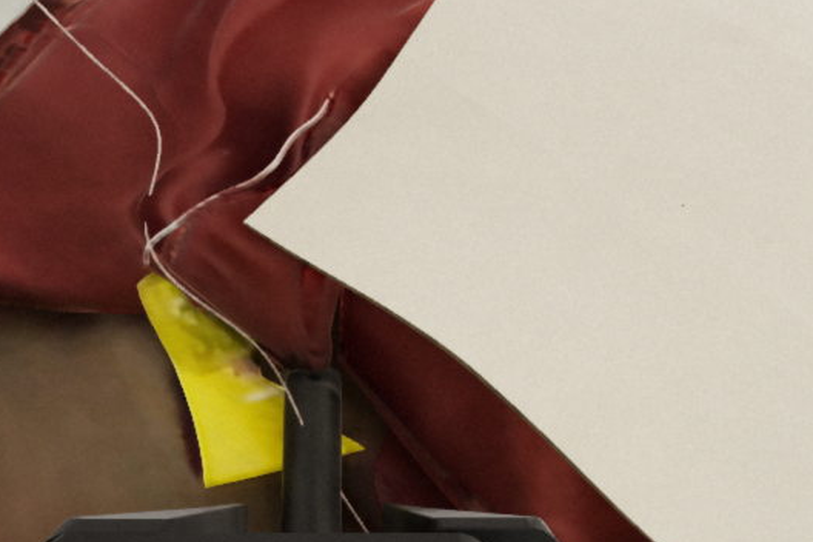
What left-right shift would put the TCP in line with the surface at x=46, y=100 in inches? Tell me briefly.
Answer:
3.0 inches left or so.
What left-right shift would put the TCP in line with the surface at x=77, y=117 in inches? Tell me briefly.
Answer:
2.6 inches left or so.
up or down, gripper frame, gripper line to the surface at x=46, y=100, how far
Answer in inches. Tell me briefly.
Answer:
About 4.6 inches up.
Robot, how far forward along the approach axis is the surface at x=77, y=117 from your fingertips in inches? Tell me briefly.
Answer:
0.2 inches along the approach axis.
